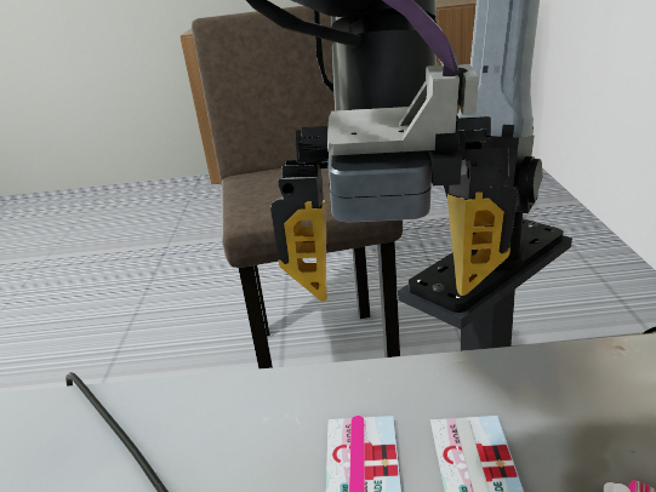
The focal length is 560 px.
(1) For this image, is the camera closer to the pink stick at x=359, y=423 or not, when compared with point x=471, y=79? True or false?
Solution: False
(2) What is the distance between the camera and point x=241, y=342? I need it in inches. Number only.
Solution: 72.4
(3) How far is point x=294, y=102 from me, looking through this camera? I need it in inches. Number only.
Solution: 62.0
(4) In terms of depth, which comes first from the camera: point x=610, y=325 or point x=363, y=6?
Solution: point x=363, y=6
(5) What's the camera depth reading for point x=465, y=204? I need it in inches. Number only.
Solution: 11.5
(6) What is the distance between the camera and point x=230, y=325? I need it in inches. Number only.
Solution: 76.1
